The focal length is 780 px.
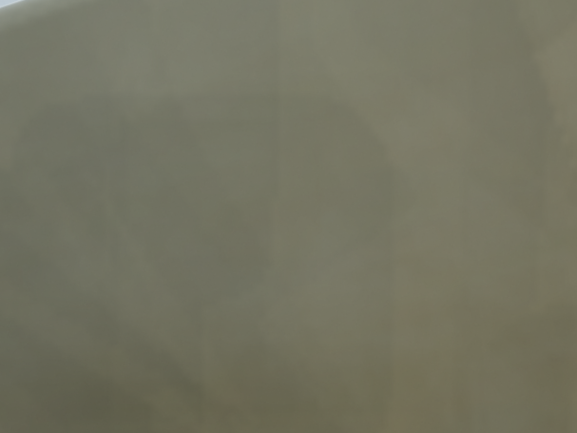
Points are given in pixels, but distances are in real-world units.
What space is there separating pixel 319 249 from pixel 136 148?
0.083ft

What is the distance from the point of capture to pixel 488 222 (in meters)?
0.095

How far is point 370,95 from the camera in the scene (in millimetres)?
96

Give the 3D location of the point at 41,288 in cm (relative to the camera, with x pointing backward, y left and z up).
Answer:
(-9.2, 3.0, -0.9)

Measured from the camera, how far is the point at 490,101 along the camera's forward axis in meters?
0.096

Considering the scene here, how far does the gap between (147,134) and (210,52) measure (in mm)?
12

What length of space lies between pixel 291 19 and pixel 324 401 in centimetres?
4.6

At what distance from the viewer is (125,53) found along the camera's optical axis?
95 mm

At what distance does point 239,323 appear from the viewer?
0.303 ft

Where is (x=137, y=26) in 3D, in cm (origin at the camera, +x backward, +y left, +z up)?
(-9.5, 1.8, 2.3)

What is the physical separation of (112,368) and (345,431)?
0.094 ft

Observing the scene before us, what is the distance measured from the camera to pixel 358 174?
0.095m

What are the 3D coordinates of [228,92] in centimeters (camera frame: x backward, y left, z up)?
(-9.5, 0.7, 1.5)

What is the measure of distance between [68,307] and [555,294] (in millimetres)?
58

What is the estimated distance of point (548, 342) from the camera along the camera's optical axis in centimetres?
9.4

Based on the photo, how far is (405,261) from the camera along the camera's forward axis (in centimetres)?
9.4

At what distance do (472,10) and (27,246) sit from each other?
6.1 cm

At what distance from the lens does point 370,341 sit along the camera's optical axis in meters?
0.093
